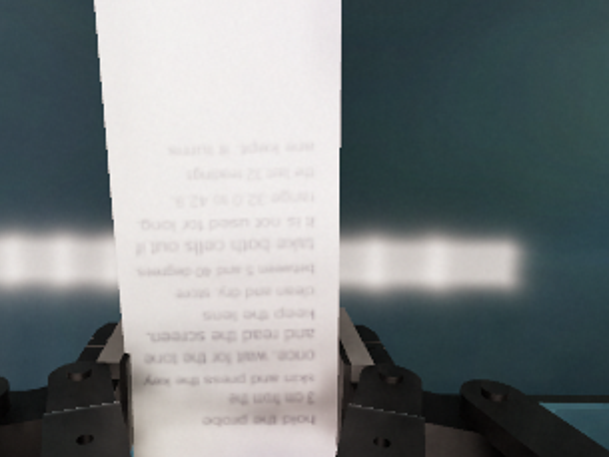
Operator: What's the camera's distance to the spot at (460,144)?
A) 43.7 cm
B) 14.5 cm
C) 8.3 cm
D) 25.2 cm
Robot: D) 25.2 cm
Operator: Distance of the spot at (134,174) from the lens?
A) 16.3 cm
B) 10.6 cm
Robot: B) 10.6 cm
Operator: Identify whichever of the spot at (350,446) and the spot at (542,376) lies farther from the camera.
A) the spot at (542,376)
B) the spot at (350,446)
Robot: A) the spot at (542,376)
Operator: camera-to-spot at (274,316) minus camera-to-spot at (366,452)?
A) 8.1 cm
B) 1.8 cm
C) 3.9 cm
D) 16.9 cm
Robot: C) 3.9 cm
